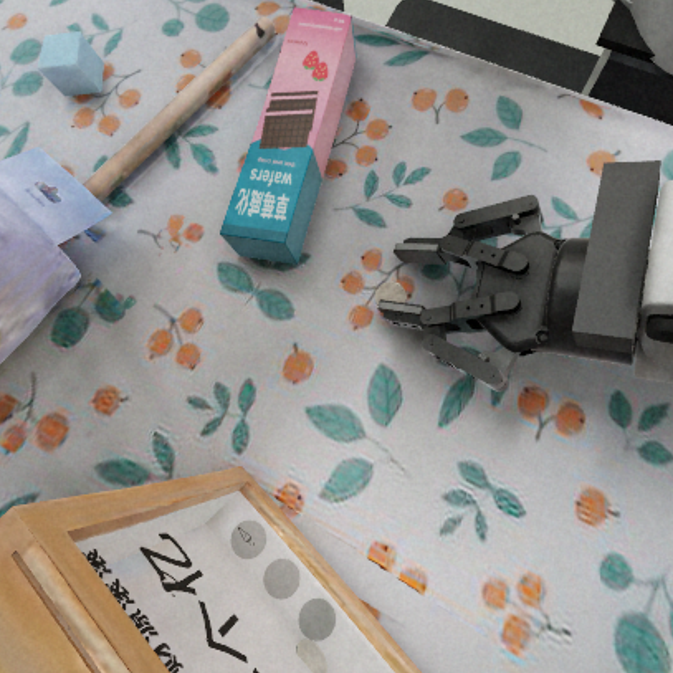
The offset in depth of the light blue cube block seen at [86, 70] relative to the spot at pixel [37, 617] is 28.8 centimetres.
The offset in depth of the spot at pixel [640, 374] relative to the spot at pixel [19, 668] is 11.1 centimetres.
The offset in depth of the spot at pixel [40, 319] relative to the spot at pixel [607, 171] is 18.3 centimetres.
The offset in depth of the wooden rolling pin seen at [199, 93] relative to the spot at pixel [478, 361] is 12.4 centimetres.
